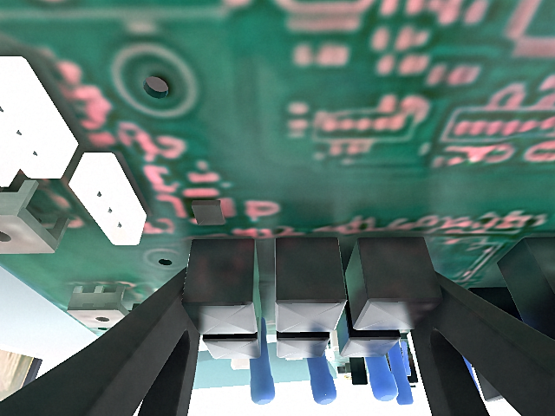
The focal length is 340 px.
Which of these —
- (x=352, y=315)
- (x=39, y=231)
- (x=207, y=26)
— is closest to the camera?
(x=207, y=26)

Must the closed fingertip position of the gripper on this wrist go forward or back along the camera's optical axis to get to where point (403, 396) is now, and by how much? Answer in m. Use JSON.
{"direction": "forward", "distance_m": 0.019}

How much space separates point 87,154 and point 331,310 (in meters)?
0.054

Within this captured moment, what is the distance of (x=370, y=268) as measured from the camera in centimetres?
7.2

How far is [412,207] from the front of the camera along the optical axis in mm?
68

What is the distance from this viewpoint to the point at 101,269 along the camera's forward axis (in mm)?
87

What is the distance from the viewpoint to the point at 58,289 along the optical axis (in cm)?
9.7

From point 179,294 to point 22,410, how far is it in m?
0.031

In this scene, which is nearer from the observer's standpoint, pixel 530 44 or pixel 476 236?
pixel 530 44

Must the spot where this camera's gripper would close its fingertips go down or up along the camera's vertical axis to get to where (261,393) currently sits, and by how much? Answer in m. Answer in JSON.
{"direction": "down", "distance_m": 0.033}

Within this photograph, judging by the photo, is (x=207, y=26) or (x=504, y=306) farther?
(x=504, y=306)

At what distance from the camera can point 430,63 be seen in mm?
44

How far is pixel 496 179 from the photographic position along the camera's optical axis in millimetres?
62

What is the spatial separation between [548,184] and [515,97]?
0.082 feet

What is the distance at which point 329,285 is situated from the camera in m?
0.069

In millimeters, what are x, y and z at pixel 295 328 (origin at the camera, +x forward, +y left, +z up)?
(79, -4, -28)

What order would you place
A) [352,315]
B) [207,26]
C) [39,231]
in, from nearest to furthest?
[207,26], [39,231], [352,315]

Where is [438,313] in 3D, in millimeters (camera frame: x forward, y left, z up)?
(71, -34, -22)

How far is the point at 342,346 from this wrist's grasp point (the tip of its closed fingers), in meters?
0.026

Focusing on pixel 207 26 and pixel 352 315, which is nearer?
pixel 207 26

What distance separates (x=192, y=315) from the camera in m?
0.072

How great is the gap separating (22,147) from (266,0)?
0.127 feet

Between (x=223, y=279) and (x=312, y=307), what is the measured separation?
1.9cm

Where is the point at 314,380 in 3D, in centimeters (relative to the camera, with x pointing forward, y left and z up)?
(10.0, -1.1, -5.1)

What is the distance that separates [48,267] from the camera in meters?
0.086

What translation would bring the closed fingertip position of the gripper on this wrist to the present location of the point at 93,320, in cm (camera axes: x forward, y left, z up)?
(1.1, 6.0, -1.3)
